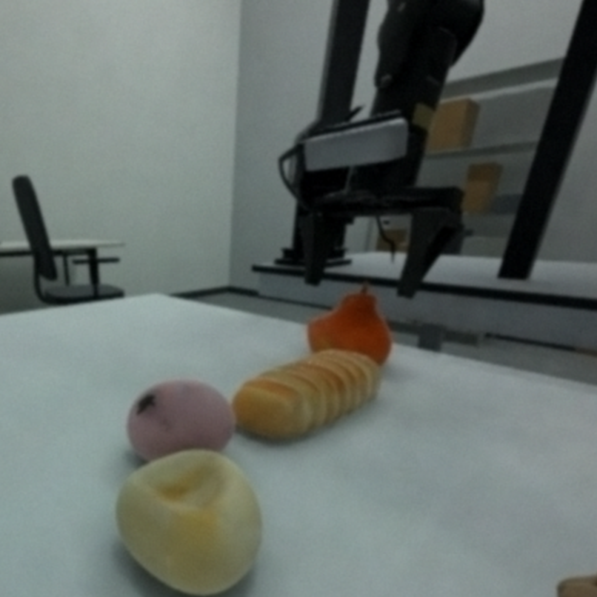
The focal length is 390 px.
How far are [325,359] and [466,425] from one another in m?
0.118

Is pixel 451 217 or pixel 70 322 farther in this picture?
pixel 70 322

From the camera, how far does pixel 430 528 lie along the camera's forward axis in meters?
0.207

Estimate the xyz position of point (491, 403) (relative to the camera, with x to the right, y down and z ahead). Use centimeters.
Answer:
(15.5, 10.4, 39.0)

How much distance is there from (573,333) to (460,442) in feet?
0.847

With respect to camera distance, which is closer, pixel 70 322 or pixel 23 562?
pixel 23 562

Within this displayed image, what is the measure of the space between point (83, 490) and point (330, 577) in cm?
13.9

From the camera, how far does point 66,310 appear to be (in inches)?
24.34

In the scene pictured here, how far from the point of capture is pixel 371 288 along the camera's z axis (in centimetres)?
61.6

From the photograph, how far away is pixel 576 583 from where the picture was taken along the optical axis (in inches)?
5.03

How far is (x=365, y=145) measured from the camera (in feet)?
1.222

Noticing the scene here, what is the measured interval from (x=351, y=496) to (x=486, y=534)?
0.211 feet

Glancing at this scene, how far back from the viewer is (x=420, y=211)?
0.399 m

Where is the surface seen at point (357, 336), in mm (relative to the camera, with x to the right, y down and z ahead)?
(49, 50, 438)

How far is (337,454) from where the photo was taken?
266mm

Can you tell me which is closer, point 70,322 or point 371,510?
point 371,510

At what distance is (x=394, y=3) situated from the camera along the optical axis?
0.454 metres
